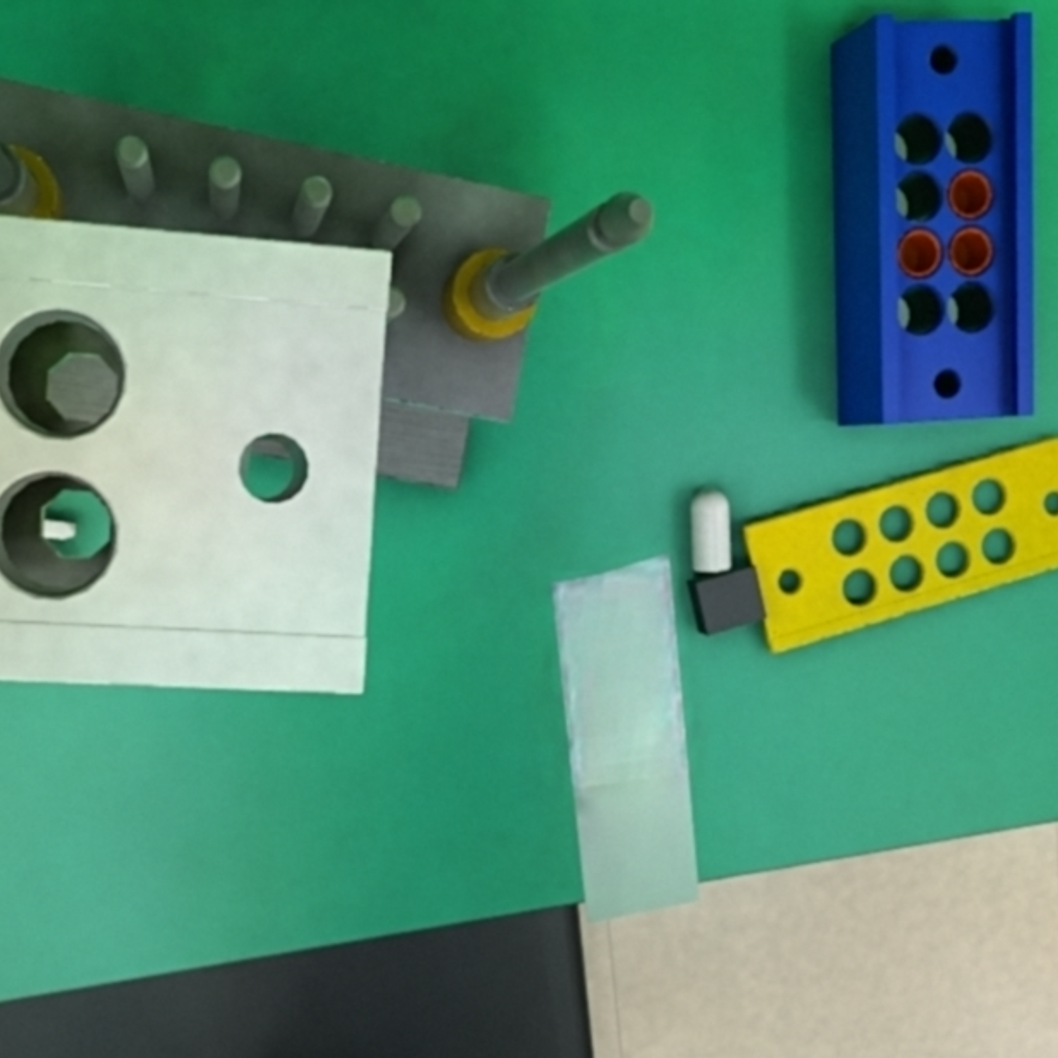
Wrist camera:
[request] The blue tray at (891, 355) — depth?
A) 70 cm
B) 42 cm
[reply] B)
[request] From the image, estimate how long the blue tray at (891, 355) really is.
A) 7 cm
B) 4 cm
C) 15 cm
[reply] C)
